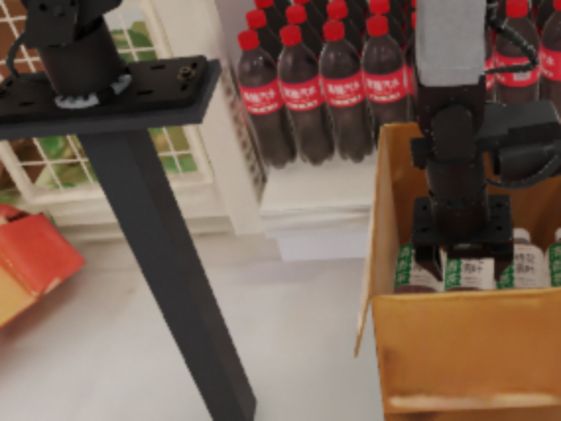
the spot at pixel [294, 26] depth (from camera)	1025 mm.
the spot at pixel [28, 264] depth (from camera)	1187 mm.
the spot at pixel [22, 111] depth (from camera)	649 mm.
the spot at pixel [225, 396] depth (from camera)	932 mm.
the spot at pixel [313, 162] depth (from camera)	1143 mm.
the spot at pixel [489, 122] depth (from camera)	652 mm.
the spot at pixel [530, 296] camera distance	675 mm.
